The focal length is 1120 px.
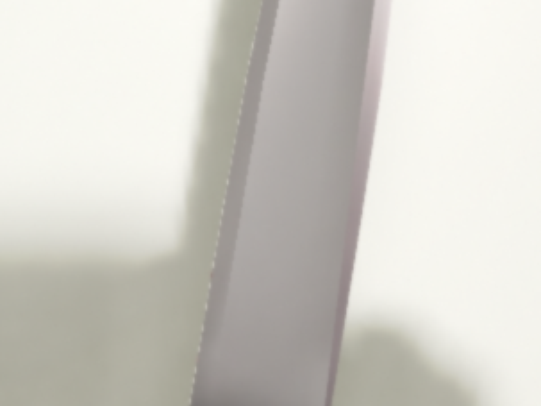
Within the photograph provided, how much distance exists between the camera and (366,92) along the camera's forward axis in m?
0.08

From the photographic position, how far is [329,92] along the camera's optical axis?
83 mm

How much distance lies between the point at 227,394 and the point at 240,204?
0.053ft

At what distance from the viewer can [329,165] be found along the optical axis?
3.35 inches

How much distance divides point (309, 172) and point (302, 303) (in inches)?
0.43

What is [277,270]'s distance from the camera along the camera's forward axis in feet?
0.29

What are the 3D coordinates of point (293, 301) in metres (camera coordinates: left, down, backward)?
(-0.002, 0.008, -0.088)

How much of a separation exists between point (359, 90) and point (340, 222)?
0.01m

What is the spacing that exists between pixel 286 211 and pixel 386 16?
0.65 inches

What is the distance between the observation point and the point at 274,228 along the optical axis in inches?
3.39

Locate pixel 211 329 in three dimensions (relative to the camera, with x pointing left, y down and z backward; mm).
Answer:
(5, 10, -89)

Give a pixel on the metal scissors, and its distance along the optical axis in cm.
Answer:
(297, 42), 8.1 cm

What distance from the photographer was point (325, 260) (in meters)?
0.09

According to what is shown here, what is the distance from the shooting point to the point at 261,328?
0.09 m

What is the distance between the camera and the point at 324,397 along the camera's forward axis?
3.62 inches
